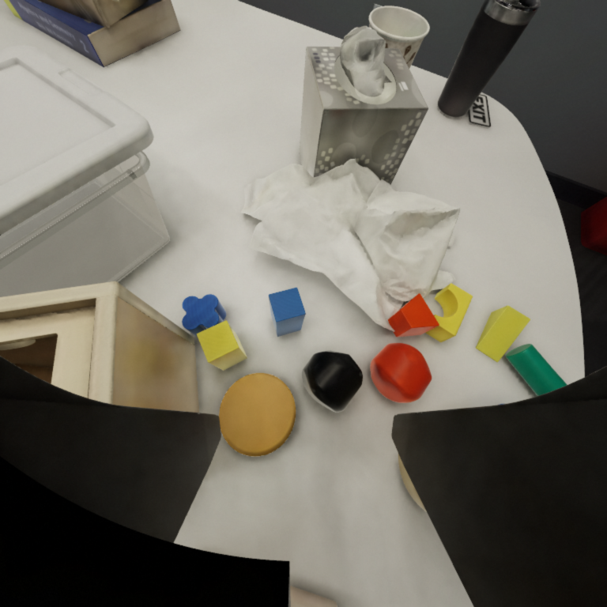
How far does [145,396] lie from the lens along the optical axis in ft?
0.508

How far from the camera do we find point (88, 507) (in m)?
0.044

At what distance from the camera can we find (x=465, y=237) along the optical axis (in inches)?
14.30

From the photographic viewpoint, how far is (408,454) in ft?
0.299

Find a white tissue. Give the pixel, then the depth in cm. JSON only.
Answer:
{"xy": [360, 58], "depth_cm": 25.8}

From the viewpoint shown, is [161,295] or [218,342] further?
[161,295]

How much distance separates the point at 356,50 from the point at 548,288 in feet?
1.258

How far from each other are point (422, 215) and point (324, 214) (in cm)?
11.1

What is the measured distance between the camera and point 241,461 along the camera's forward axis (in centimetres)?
23.8

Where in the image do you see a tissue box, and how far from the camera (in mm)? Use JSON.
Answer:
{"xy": [380, 136], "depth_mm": 277}

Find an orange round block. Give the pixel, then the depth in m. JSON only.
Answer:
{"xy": [267, 417], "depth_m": 0.237}

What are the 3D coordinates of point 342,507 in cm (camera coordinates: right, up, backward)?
(3.7, -19.2, -23.1)

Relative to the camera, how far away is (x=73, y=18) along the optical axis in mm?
411

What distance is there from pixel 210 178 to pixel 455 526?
0.426 meters

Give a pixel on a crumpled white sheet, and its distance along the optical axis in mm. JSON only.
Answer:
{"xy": [399, 237], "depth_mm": 279}

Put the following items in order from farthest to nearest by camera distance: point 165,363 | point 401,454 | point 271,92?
point 271,92 → point 165,363 → point 401,454

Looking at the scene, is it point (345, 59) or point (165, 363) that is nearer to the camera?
point (165, 363)

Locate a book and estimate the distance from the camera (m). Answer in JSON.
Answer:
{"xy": [130, 32], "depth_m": 0.438}

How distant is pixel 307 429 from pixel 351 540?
0.098 meters

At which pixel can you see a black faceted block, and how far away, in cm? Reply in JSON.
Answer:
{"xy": [331, 384], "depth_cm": 22.1}

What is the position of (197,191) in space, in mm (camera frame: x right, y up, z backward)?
(-152, 161, -353)

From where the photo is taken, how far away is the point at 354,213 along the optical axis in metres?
0.310

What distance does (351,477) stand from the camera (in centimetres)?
24.0
